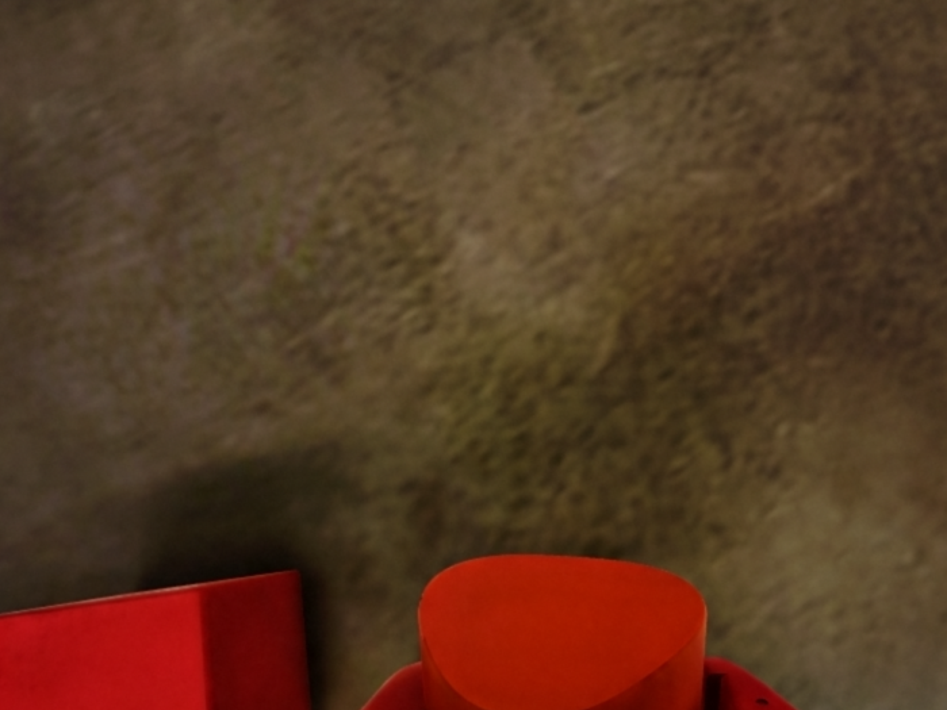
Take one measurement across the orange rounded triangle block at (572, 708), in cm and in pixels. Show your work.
Physical span ≈ 3.4 cm
Edge pixels: (426, 708), (700, 708)
Span in the image = 700 − 426 = 274 px
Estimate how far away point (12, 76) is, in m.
0.17
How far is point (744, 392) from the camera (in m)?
0.15
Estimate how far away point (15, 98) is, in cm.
16.9
